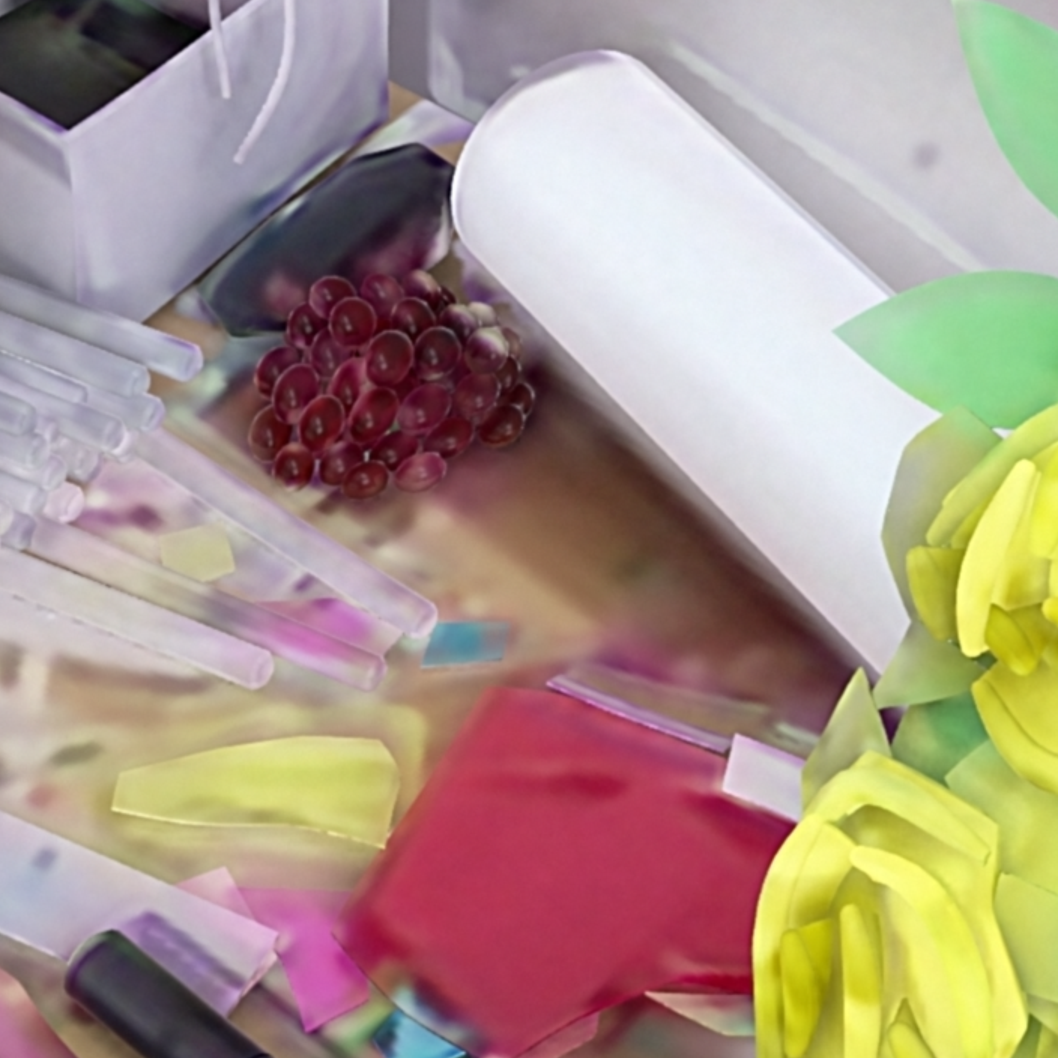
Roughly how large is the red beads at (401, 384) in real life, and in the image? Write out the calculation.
True span ≈ 4.9 cm
Endpoints: (260, 394), (518, 376)
Span in pixels = √((518 − 260)² + (394 − 376)²) = 259 px
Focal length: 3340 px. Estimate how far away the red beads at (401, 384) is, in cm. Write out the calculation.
Distance from the camera = focal length × true span ÷ span in pixels = 3340 × 4.9 ÷ 259 = 63.2 cm
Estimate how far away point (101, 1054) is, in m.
0.51
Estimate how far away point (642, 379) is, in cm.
60.1
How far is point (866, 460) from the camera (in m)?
0.56
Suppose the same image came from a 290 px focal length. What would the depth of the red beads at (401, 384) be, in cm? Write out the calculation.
Distance from the camera = focal length × true span ÷ span in pixels = 290 × 4.9 ÷ 259 = 5.5 cm
